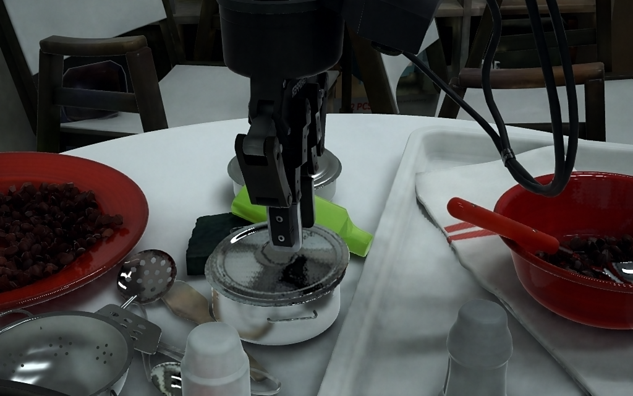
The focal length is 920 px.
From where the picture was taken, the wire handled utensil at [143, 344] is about 616 millimeters away.
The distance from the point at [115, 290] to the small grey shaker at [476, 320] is 291 millimeters.
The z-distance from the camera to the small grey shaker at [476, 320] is 528 millimeters.
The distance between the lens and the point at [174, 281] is 675 millimeters.
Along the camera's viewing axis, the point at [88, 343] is 597 millimeters out.
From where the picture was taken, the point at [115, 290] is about 691 millimeters away.
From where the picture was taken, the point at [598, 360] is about 601 millimeters away.
